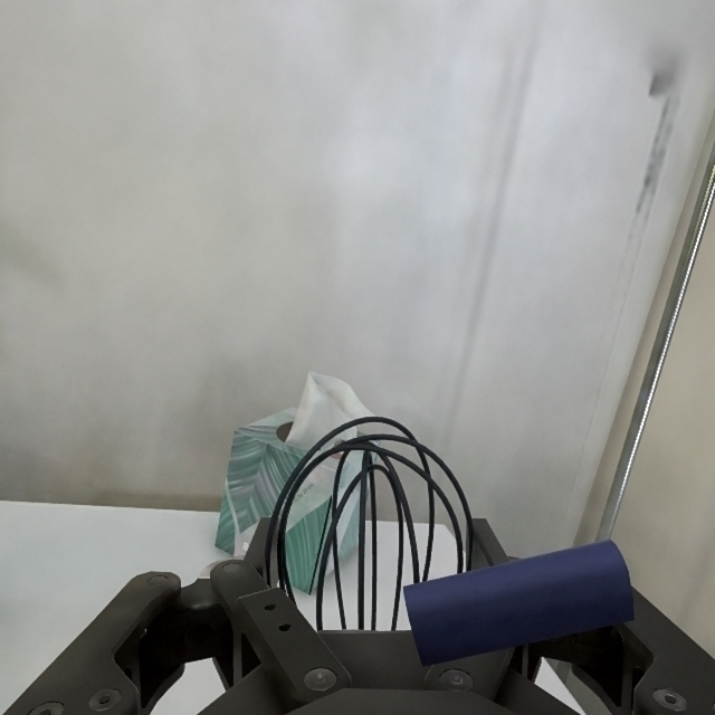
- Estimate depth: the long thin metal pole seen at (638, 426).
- Depth: 0.580 meters.
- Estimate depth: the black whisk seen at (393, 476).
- Depth: 0.169 meters.
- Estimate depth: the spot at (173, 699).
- Depth: 0.388 meters.
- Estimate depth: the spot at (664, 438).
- Depth: 0.893 meters.
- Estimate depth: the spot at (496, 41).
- Depth: 0.778 meters.
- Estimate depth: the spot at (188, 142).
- Depth: 0.715 meters.
